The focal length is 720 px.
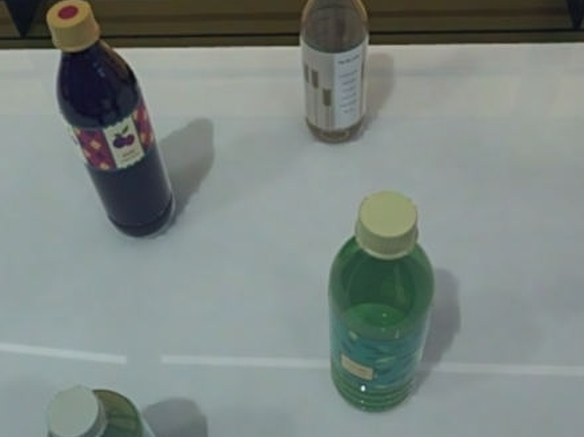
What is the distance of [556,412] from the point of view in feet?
1.770

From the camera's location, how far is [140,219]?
605 millimetres

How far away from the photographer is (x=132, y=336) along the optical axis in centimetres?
58.5

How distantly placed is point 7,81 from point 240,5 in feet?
0.901

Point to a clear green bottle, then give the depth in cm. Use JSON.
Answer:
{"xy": [372, 288], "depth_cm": 39.9}

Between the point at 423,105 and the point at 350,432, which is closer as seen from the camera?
the point at 350,432

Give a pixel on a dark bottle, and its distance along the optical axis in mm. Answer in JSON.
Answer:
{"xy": [100, 93], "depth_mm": 489}

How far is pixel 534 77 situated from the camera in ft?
2.359

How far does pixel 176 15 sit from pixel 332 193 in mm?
308

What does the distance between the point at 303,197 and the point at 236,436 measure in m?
0.218

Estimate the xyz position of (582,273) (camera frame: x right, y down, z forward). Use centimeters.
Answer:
(23.0, 4.3, 59.9)

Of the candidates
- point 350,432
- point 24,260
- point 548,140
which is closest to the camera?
point 350,432

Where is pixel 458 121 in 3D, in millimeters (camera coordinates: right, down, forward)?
(157, -93, 693)

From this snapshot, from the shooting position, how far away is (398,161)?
0.670m

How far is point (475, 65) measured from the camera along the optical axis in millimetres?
732

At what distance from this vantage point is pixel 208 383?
56.1cm

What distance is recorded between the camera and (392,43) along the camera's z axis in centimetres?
75.8

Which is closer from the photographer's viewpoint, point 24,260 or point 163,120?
point 24,260

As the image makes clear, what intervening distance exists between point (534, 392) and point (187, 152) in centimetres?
36.3
